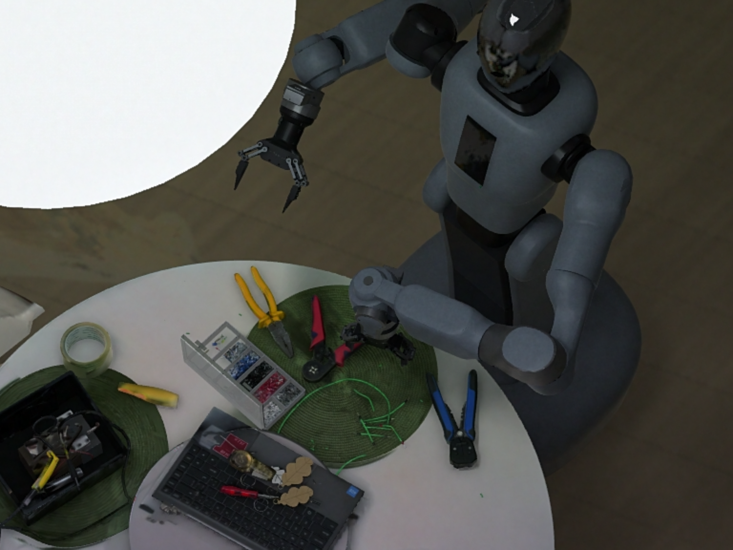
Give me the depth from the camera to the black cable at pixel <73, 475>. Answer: 429 centimeters.
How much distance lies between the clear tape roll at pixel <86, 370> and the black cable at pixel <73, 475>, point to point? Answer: 26 centimeters.
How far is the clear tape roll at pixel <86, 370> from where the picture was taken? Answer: 447 centimeters.
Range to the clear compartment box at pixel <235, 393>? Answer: 439 centimeters.
